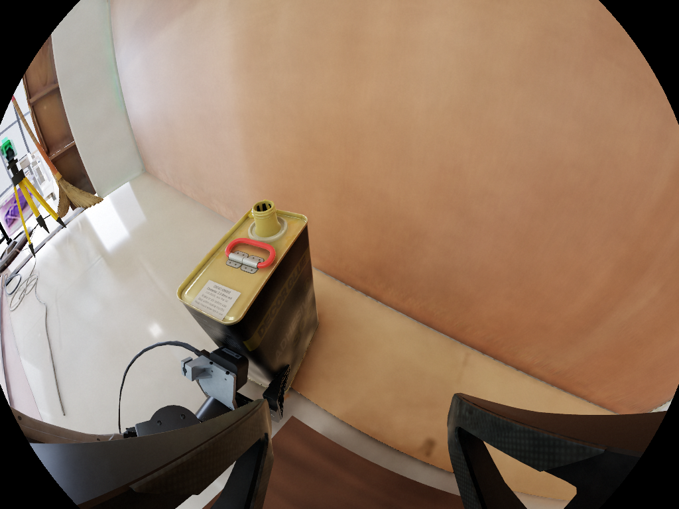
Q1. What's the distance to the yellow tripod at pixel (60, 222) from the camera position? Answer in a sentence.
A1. The range from the camera to the yellow tripod at pixel (60, 222) is 70.1 cm.

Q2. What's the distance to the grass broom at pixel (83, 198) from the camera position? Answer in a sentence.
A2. The range from the camera to the grass broom at pixel (83, 198) is 81.7 cm.

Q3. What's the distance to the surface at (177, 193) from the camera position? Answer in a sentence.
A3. The range from the camera to the surface at (177, 193) is 86.7 cm.

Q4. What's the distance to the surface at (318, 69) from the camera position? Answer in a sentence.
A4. The range from the camera to the surface at (318, 69) is 27.7 cm.

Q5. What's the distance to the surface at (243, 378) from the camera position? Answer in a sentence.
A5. The range from the camera to the surface at (243, 378) is 24.7 cm.

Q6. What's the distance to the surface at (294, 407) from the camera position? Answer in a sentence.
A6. The range from the camera to the surface at (294, 407) is 36.0 cm.

